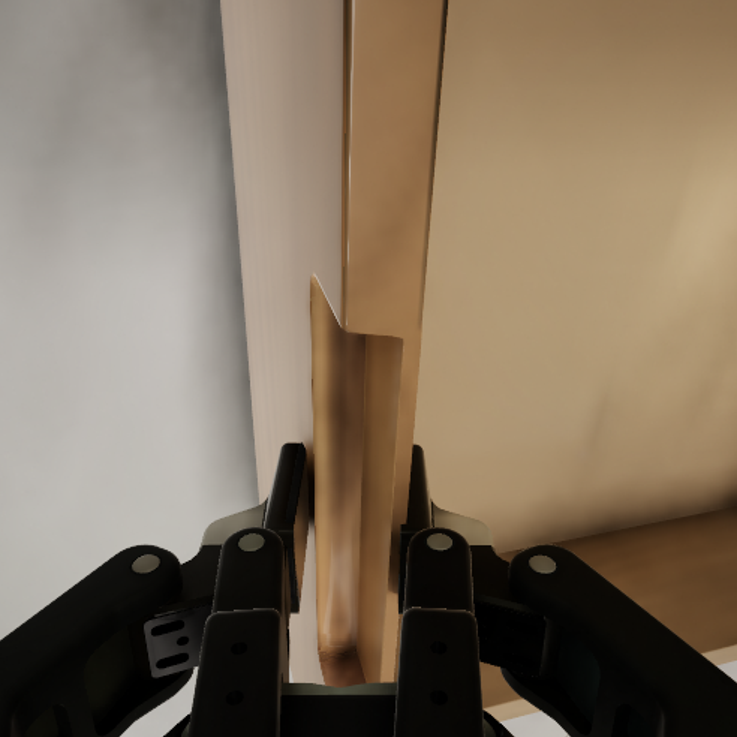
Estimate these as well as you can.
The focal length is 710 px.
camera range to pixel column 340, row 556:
17.9 cm
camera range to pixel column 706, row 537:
34.1 cm
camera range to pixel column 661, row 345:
28.2 cm
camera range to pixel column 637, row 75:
21.5 cm
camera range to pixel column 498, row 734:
10.3 cm
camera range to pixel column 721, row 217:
25.4 cm
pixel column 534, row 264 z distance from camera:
24.4 cm
